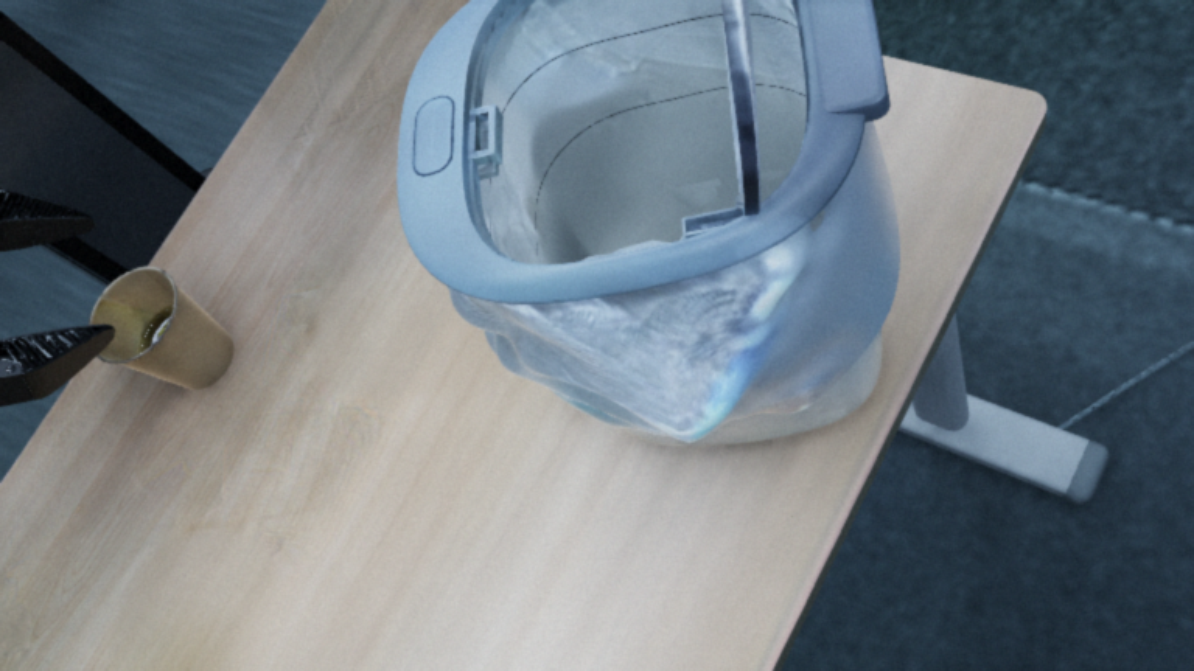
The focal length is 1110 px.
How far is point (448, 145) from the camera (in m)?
0.511
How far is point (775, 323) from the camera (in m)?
0.475
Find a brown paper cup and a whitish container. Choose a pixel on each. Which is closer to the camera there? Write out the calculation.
Brown paper cup: at (192, 361), depth ≈ 79.6 cm
Whitish container: at (832, 285), depth ≈ 48.9 cm
Compare the depths: 48.9 < 79.6
Closer to the camera: whitish container
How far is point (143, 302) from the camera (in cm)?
81.5
